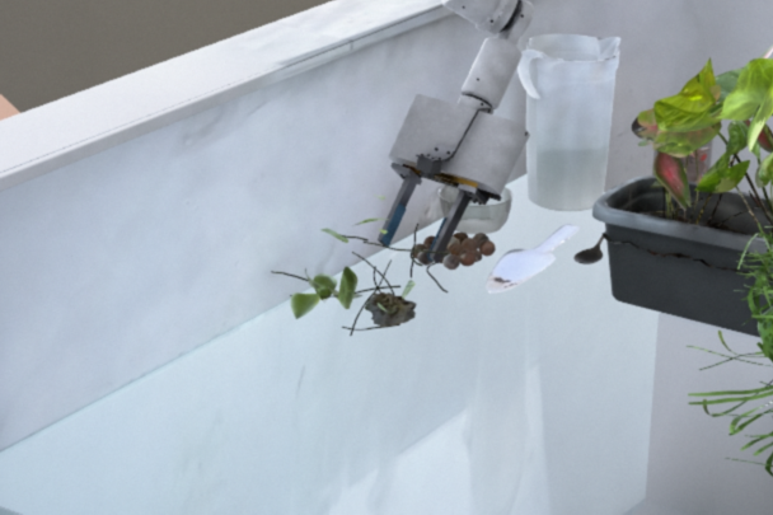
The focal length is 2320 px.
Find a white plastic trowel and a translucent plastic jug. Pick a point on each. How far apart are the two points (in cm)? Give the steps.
White plastic trowel: pixel (506, 274), depth ≈ 300.2 cm
Translucent plastic jug: pixel (554, 83), depth ≈ 316.9 cm
Gap across the image ≈ 26.0 cm
Depth gap = 316.9 − 300.2 = 16.7 cm
Total distance = √(gap across the image² + depth gap²) = √(26.0² + 16.7²) = 30.9 cm
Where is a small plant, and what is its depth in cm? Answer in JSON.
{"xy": [385, 304], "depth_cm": 281.7}
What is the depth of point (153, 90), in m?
2.658
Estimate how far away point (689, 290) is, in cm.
287.1
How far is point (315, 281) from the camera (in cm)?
289.8
